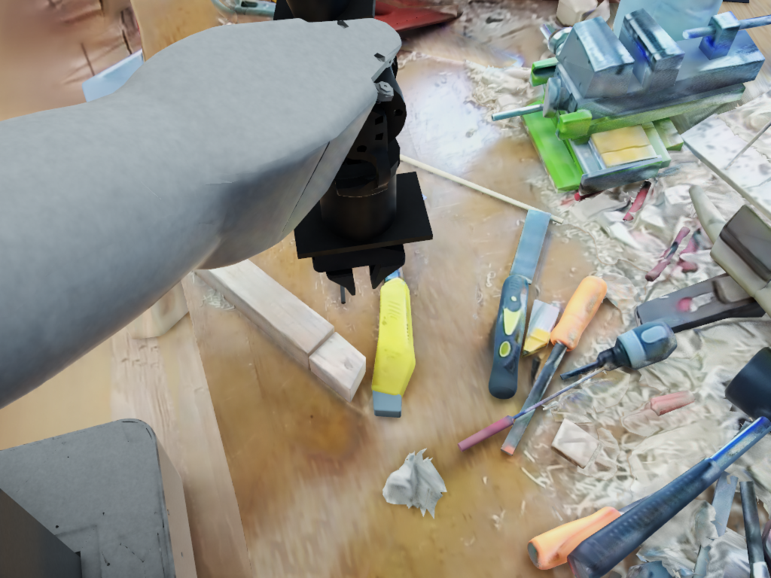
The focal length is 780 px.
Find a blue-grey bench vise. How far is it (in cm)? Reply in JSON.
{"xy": [622, 97], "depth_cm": 81.4}
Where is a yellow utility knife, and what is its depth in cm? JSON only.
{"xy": [391, 355], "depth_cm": 71.1}
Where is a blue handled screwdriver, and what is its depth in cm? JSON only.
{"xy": [652, 346], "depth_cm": 69.2}
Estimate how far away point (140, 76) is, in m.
0.37
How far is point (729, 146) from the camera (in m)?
0.85
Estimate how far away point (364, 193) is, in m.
0.52
